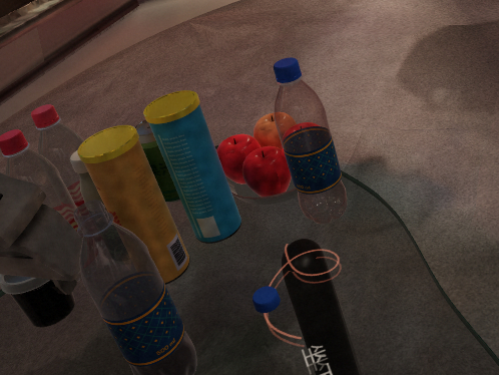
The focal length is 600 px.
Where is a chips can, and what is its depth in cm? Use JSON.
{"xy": [198, 169], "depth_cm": 76.6}
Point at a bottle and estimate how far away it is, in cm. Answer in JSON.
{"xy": [314, 167], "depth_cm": 74.2}
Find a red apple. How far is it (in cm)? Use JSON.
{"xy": [266, 163], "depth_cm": 82.6}
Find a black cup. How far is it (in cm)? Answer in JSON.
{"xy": [42, 304], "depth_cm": 65.9}
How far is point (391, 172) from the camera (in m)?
1.539
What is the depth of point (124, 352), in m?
0.575
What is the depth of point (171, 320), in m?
0.581
